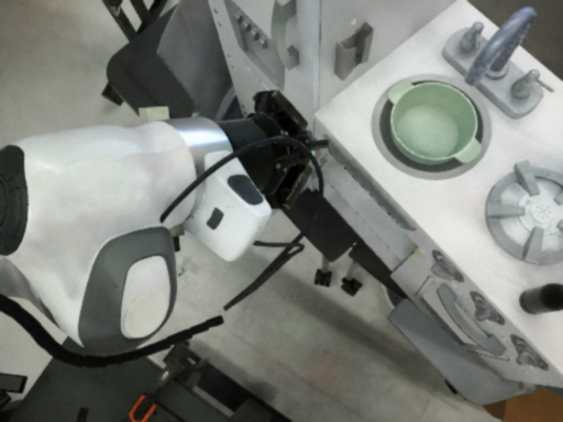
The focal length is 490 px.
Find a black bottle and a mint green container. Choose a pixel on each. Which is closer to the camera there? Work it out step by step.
Black bottle: at (533, 299), depth: about 57.1 cm
Mint green container: at (434, 121), depth: about 72.5 cm
Depths: 57.1 < 72.5
Closer to the camera: black bottle
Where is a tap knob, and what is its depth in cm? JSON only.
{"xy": [471, 43], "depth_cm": 67.3}
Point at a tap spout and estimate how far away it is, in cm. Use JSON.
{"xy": [518, 30], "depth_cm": 54.0}
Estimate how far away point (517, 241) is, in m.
0.628
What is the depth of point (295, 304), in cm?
150.6
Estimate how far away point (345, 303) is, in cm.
149.6
